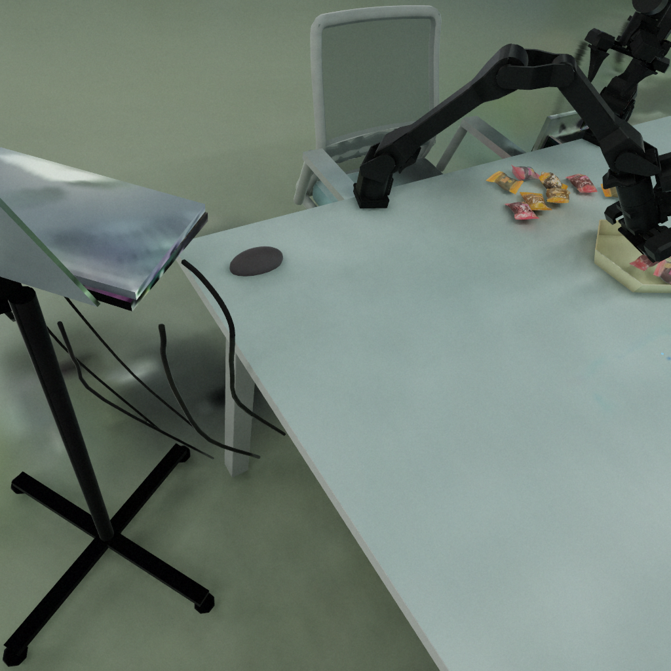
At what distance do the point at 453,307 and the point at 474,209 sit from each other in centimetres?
32.5

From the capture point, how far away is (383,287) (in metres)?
1.04

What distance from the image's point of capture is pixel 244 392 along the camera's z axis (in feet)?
4.16

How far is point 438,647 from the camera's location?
657 mm

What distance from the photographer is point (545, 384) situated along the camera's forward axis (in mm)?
946

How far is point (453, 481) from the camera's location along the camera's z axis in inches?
31.54

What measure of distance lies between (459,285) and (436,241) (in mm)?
127

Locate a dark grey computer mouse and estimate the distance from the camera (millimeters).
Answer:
[265, 257], 998 millimeters

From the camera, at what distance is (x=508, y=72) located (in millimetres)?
912

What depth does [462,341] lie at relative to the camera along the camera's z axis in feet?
3.22

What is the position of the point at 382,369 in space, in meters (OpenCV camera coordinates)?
(0.076, 0.056, 0.913)

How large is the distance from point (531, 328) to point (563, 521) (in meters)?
0.37

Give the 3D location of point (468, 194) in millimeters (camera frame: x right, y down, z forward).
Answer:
(301, -321, 1282)

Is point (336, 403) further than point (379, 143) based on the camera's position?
No

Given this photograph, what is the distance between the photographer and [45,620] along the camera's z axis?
3.977 ft

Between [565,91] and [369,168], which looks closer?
[565,91]

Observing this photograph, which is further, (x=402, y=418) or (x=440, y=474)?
(x=402, y=418)

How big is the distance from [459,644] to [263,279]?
0.64 meters
